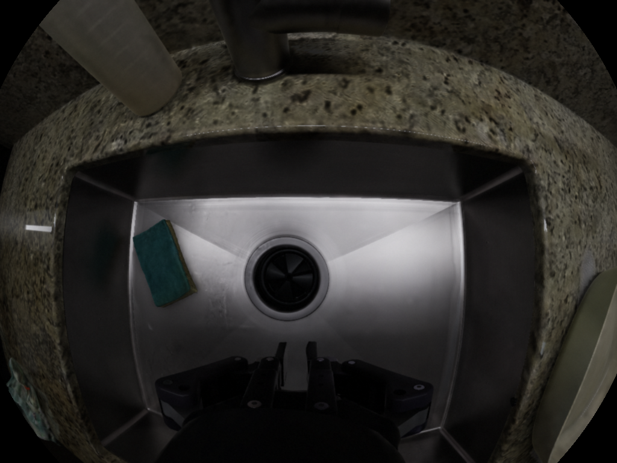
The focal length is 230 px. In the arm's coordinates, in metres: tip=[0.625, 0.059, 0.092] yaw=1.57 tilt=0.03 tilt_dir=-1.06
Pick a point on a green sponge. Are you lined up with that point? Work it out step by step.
Green sponge: at (161, 263)
Spot straight below the gripper: (305, 316)
Gap right in the image ~ -0.204 m
Gap up in the image ~ 0.066 m
Image right, in the arm's axes = (cos(yaw), sin(yaw)) = (cos(1.57), sin(1.57)) = (0.001, 1.000)
Image up, in the arm's axes = (-sin(yaw), cos(yaw)) = (-1.000, 0.001)
Move = gap right * image right + gap up * image up = -0.204 * (0.001, 1.000) + 0.066 * (-1.000, 0.001) = (-0.066, -0.204) m
Goal = tip + move = (0.625, 0.059) + (-0.066, -0.204) = (0.559, -0.145) m
Distance to move = sqrt((-0.066)**2 + (-0.204)**2) = 0.214 m
Lined up (within 0.02 m)? 0.214 >= 0.02, so no
